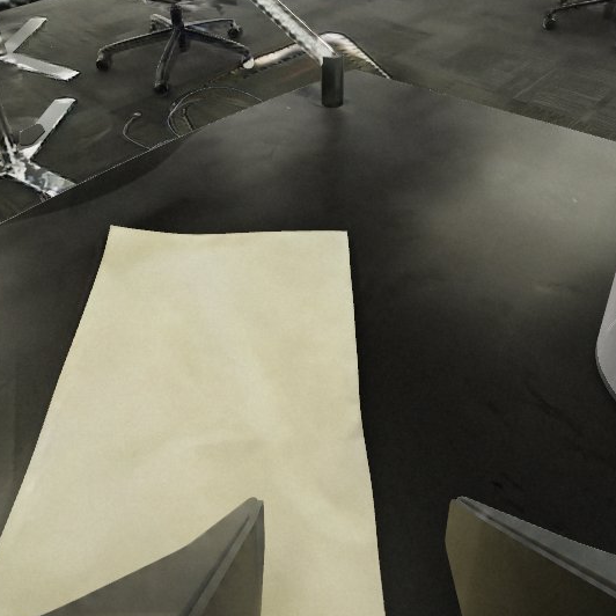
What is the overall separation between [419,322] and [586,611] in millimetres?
176

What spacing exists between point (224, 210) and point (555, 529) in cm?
18.6

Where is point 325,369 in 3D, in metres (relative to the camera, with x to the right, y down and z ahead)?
(0.006, 0.020, 0.219)

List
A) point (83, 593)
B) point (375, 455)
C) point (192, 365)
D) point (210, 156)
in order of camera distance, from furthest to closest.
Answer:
point (210, 156)
point (192, 365)
point (375, 455)
point (83, 593)

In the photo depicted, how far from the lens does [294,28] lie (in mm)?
336

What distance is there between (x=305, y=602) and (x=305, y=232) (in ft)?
0.477

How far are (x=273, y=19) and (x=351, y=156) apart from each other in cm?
10.6

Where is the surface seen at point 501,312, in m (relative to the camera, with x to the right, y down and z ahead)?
(0.077, -0.001, 0.242)

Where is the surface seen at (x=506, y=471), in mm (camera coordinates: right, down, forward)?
(61, 48, 198)

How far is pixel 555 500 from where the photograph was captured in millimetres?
192

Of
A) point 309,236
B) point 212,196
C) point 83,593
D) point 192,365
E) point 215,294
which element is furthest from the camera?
point 212,196

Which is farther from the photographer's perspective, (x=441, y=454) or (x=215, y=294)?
(x=215, y=294)

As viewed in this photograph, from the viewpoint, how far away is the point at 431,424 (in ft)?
0.685

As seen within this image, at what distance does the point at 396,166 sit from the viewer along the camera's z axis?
0.312m

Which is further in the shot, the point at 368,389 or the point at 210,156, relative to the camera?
the point at 210,156

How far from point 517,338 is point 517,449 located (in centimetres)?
4.7

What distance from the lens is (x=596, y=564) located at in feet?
0.225

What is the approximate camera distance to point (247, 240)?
0.870 feet

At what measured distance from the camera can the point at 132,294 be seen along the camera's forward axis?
9.63 inches

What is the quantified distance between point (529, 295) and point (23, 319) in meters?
0.204

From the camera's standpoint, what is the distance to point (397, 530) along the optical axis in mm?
186

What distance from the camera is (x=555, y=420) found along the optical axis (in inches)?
8.25

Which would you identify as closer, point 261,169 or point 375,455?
point 375,455
